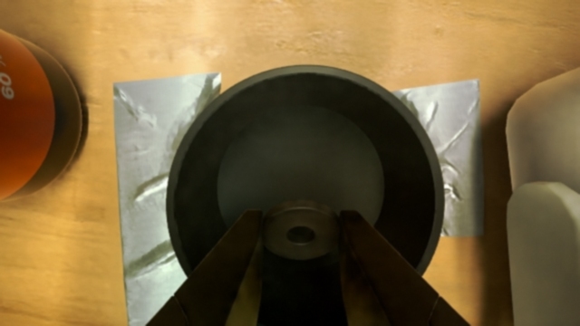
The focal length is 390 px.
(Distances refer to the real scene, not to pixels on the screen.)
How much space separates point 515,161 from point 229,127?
10.7 cm

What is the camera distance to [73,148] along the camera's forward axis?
0.17 meters

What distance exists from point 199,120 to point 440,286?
0.446ft

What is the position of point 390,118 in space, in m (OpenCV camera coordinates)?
(0.031, -0.014, 0.122)

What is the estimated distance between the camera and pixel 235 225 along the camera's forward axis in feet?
0.29

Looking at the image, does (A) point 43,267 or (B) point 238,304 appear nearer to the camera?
(B) point 238,304

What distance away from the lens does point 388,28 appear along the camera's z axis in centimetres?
17.6

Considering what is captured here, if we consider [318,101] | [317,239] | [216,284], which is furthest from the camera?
[318,101]

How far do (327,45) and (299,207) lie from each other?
10.6 centimetres

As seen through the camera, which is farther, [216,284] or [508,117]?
[508,117]

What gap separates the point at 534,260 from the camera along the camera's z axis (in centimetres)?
12.4

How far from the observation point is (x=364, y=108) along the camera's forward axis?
13.5cm

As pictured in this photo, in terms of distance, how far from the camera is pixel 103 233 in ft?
0.59

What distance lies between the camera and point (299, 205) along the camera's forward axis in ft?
0.31

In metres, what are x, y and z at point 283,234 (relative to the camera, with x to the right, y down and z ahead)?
(-0.002, 0.018, 0.099)

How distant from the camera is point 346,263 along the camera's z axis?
86mm

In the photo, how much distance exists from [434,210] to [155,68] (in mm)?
134
